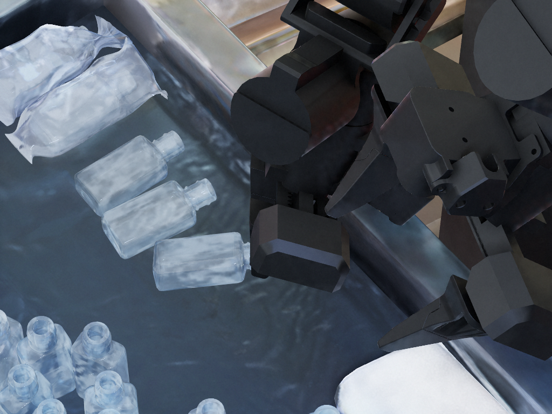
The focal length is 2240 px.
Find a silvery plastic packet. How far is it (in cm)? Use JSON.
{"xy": [82, 96], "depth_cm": 164.0}
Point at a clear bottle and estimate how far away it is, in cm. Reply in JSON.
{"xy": [178, 264], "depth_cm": 152.7}
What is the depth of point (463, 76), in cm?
124.7
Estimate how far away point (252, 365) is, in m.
1.548
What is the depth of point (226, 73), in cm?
162.3
